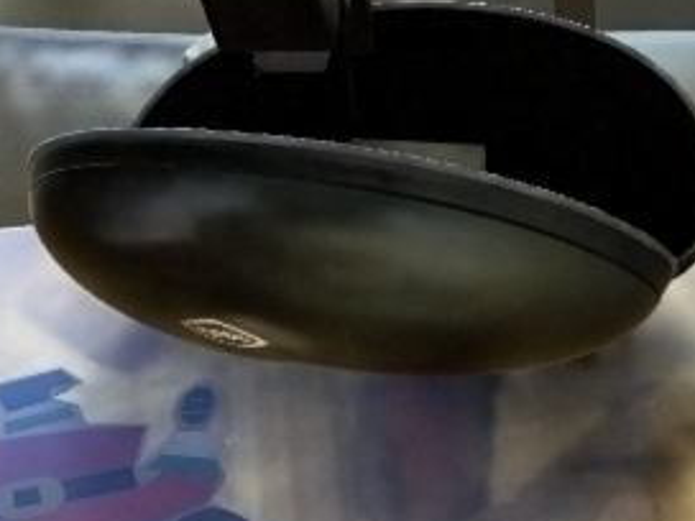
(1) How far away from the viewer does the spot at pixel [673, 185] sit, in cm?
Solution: 56.0
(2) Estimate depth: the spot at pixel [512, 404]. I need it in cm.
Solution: 51.2
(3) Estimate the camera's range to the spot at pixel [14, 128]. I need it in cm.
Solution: 163.7
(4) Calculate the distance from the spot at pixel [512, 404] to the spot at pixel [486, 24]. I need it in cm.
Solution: 11.9
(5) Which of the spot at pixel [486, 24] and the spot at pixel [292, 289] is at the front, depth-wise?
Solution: spot at pixel [292, 289]
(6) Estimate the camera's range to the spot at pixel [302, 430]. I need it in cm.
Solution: 51.0
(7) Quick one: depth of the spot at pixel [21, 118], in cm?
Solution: 163.6
